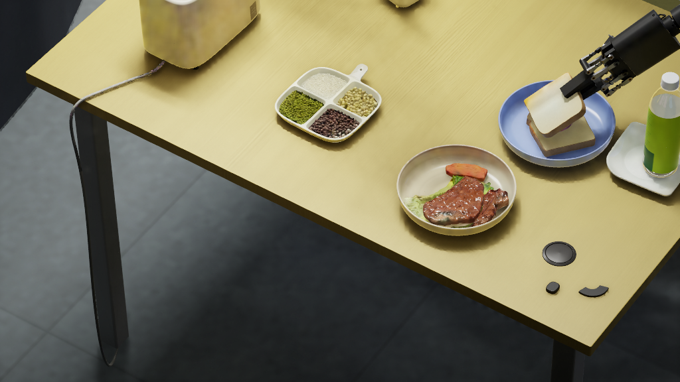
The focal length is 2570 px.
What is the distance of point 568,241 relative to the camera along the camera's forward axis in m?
4.39

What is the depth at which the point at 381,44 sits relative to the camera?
4.75 metres

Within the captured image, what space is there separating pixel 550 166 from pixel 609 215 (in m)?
0.14

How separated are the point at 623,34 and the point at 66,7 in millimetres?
1785

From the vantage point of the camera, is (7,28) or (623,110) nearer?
(623,110)

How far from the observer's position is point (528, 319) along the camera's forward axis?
4.28 metres

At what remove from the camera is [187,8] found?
4588 mm

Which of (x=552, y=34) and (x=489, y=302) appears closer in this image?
(x=489, y=302)

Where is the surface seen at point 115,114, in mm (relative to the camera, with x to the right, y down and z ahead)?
(-405, -138, 4627)

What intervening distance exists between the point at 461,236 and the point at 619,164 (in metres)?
0.33

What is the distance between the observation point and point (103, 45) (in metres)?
4.76

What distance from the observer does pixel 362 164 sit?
4.53 meters

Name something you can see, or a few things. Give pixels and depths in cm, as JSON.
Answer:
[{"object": "brown steak", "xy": [453, 205], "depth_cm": 440.4}, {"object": "white divided tray", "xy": [353, 80], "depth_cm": 465.4}, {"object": "toast slice", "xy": [546, 113], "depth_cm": 453.2}, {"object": "beige food plate", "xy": [420, 170], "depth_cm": 450.5}]

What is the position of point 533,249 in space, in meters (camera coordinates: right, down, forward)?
(0.330, 0.100, 4.381)

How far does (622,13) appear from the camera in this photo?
4805 mm

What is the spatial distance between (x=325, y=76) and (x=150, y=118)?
1.081 feet

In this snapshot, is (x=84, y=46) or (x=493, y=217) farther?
(x=84, y=46)

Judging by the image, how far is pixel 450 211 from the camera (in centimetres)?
439.1
